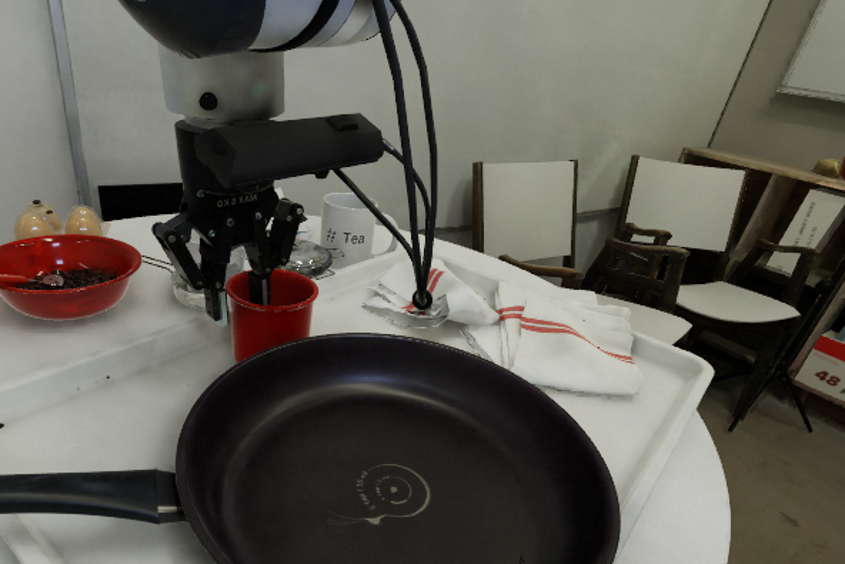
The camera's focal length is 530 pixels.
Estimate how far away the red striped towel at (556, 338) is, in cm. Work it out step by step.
Physical size ≈ 21.0 cm
Edges: (462, 329), (631, 346)
Apparent size = √((631 − 462)² + (346 − 329)²) = 170 px
Distance from the camera = focal length × physical size / apparent size = 530 × 21.0 / 170 = 65.5 cm
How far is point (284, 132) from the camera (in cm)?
35.3
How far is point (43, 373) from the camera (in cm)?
45.8
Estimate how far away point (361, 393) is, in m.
0.52
